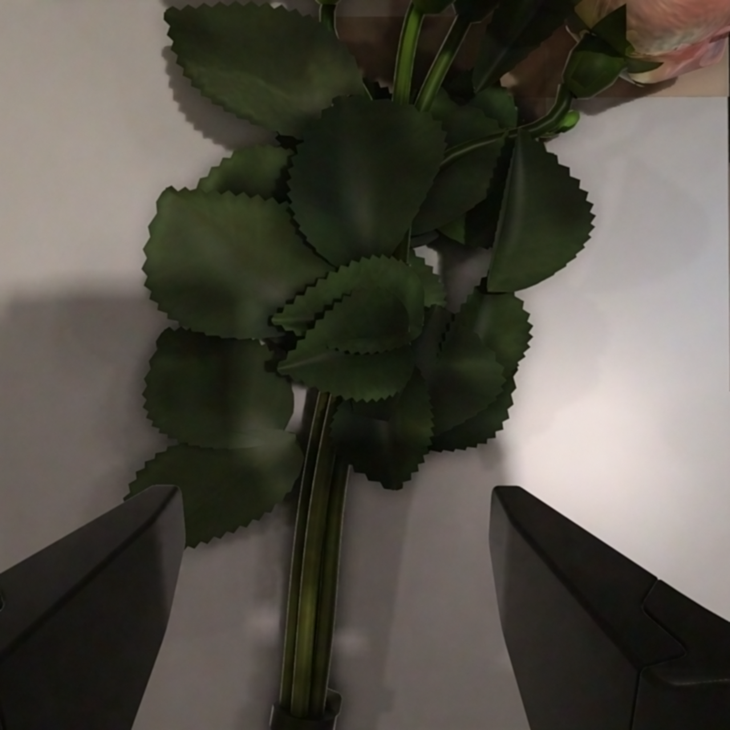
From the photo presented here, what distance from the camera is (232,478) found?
21.1 cm

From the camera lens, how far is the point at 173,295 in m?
0.196

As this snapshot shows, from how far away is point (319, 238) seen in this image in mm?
193

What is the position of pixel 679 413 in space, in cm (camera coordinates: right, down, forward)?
(9.3, 1.4, 23.3)

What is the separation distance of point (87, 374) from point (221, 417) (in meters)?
0.053

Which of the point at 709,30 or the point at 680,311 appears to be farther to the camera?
the point at 680,311

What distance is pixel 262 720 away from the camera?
230 mm

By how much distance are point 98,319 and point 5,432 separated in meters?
0.043

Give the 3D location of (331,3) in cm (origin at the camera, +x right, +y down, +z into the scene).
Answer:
(-0.9, -9.9, 21.5)

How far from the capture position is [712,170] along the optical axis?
0.774ft

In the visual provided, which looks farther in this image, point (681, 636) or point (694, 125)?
point (694, 125)

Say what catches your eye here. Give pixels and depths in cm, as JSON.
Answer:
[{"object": "pink rose bouquet", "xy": [366, 308], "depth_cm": 18.4}]

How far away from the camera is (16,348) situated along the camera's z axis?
0.236m

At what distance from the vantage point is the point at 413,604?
231 mm

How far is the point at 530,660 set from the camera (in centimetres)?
9.8

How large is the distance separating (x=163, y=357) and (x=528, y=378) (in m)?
0.105

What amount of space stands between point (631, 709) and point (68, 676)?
0.056 metres

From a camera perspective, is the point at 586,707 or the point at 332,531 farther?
the point at 332,531
